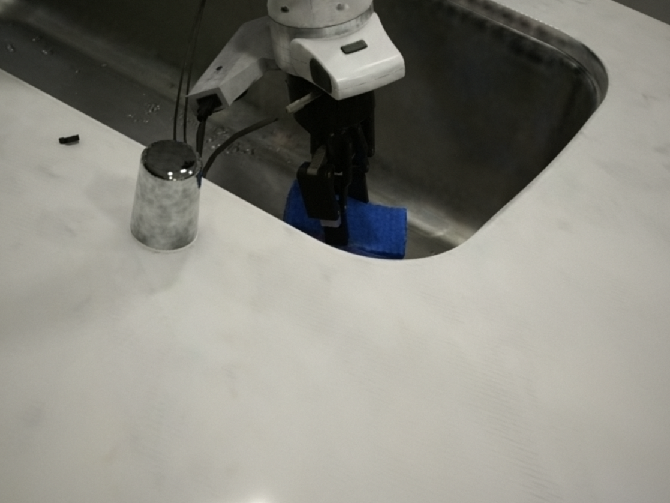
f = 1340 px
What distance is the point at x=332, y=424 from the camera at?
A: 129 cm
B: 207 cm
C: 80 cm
C
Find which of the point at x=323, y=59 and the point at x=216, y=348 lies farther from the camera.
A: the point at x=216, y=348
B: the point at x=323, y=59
B
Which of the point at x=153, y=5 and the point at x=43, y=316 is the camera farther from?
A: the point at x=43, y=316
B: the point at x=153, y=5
B
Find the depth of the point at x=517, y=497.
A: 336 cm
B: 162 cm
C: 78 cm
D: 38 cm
C
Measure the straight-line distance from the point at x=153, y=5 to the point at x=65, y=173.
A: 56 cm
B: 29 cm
A
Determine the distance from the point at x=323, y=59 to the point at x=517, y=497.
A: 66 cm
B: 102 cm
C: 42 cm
C
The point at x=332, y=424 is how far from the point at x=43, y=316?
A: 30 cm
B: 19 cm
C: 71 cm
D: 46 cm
B
